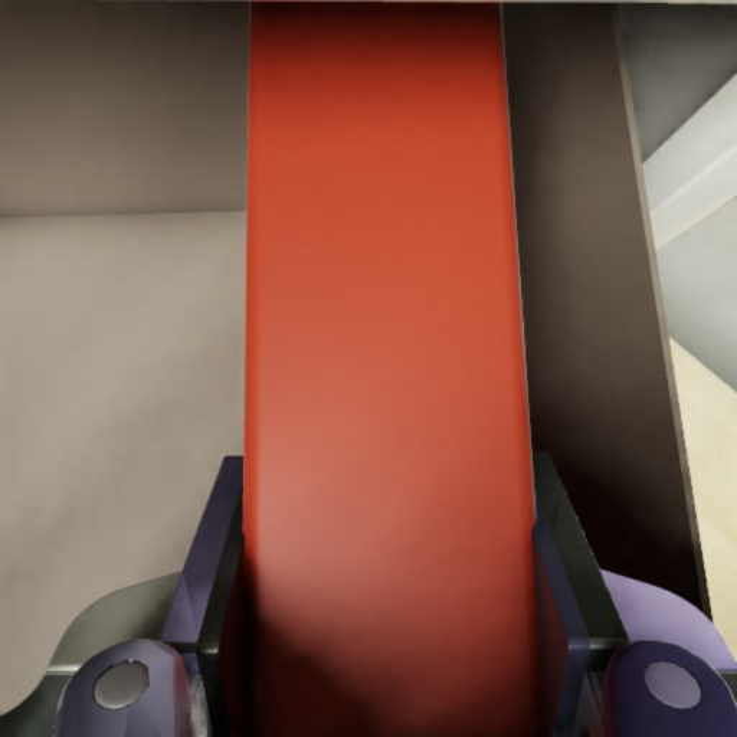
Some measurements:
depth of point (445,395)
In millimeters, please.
Estimated at 87 millimeters.
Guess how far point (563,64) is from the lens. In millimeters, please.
Approximately 150 millimeters.
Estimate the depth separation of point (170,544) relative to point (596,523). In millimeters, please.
By about 166 millimeters.
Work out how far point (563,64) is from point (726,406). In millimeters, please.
It comes to 706 millimeters.
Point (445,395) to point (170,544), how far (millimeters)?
I get 263 millimeters.
